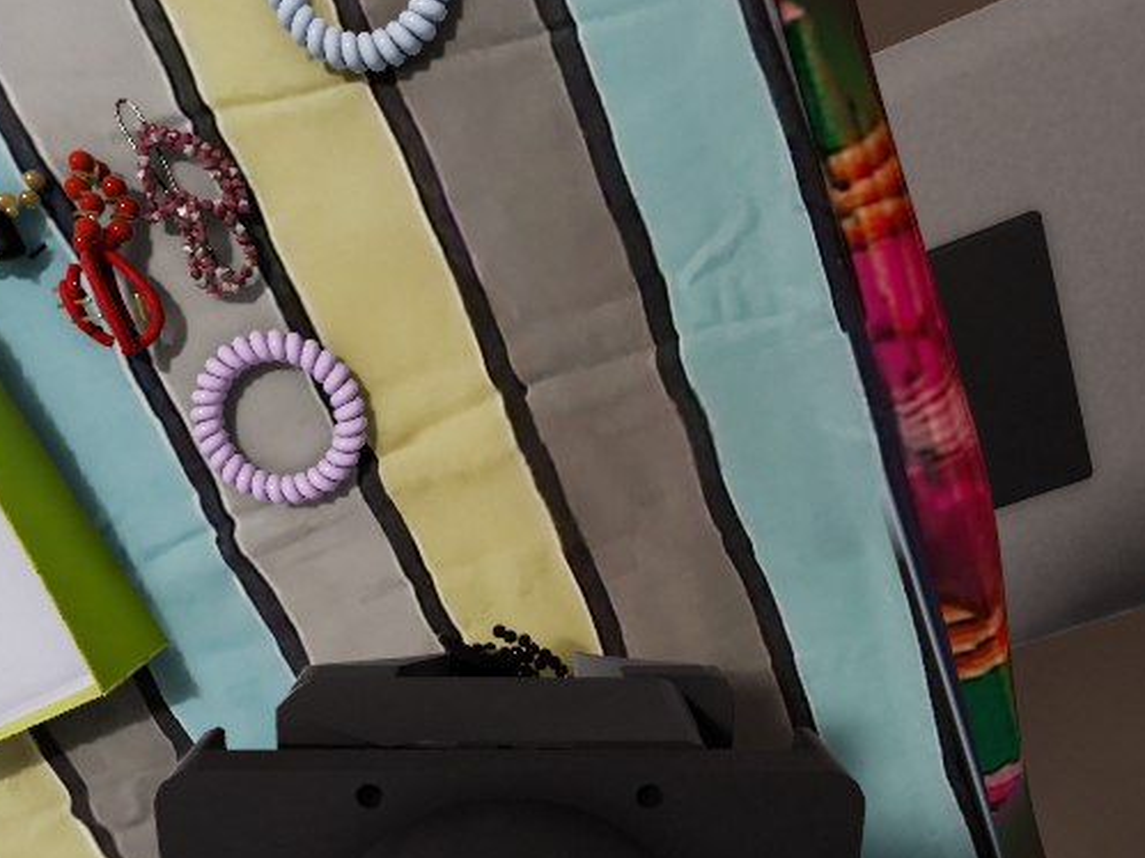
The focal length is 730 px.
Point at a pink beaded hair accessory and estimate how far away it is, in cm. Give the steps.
Location: (209, 157)
Endpoints: (147, 205), (240, 178)
Size in the image = √((240 - 147)² + (205 - 178)²) = 97 px
Actual size ≈ 2.9 cm
Distance = focal length × actual size / size in the image = 730 × 2.9 / 97 = 21.8 cm
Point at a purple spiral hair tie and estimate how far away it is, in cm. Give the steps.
Location: (209, 427)
Endpoints: (195, 407), (364, 428)
Size in the image = √((364 - 195)² + (428 - 407)²) = 170 px
Actual size ≈ 5.3 cm
Distance = focal length × actual size / size in the image = 730 × 5.3 / 170 = 22.8 cm
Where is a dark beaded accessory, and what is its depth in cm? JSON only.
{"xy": [505, 657], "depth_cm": 19.7}
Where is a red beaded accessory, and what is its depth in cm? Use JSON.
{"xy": [88, 239], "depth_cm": 20.6}
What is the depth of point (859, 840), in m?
0.10
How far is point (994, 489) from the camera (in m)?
0.54
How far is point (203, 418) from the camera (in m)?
0.23
